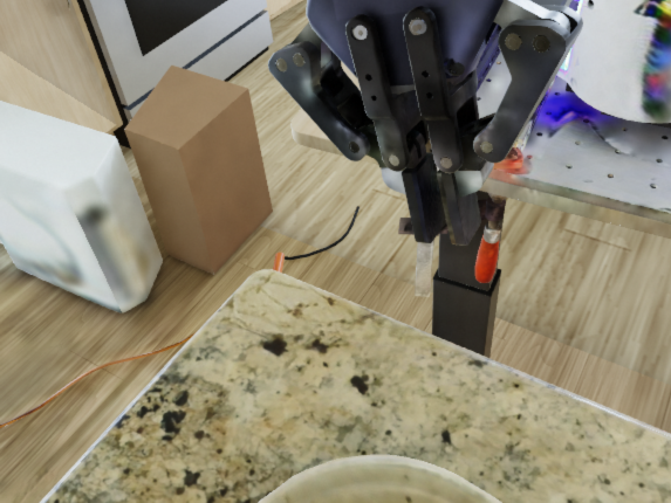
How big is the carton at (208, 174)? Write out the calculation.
Actual size ≈ 53.4 cm
Endpoints: (171, 65), (235, 251)
Apparent size = √((235 - 171)² + (251 - 65)²) = 197 px
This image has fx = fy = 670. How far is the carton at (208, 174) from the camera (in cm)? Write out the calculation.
Distance = focal length × actual size / apparent size = 670 × 53.4 / 197 = 181.6 cm
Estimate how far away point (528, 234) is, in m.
1.895
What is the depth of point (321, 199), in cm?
204.7
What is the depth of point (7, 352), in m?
1.684
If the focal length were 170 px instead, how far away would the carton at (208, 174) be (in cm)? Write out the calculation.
Distance = focal length × actual size / apparent size = 170 × 53.4 / 197 = 46.1 cm
